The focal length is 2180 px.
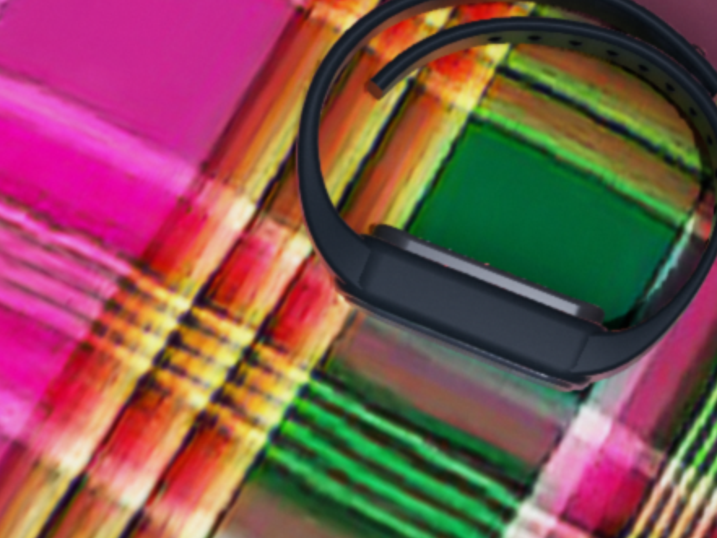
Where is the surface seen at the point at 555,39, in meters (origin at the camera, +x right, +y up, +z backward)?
(0.029, 0.034, -0.326)

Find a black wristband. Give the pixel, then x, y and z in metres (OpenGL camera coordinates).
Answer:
(365, 265), at (0.001, 0.000, -0.314)

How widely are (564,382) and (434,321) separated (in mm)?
21

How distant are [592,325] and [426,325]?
0.94 inches

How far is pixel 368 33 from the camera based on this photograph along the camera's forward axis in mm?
319

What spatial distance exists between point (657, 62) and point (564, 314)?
0.131 feet

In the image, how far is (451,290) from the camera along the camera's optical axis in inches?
12.33

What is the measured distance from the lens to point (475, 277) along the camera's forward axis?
12.38 inches

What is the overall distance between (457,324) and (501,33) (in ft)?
0.144

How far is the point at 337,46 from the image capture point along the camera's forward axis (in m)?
0.318

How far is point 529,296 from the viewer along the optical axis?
0.315m

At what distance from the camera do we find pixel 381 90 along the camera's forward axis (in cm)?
31.9

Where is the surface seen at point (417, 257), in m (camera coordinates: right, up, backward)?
(0.008, 0.002, -0.314)

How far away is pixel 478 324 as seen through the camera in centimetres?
31.3

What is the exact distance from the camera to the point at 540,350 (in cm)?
31.2
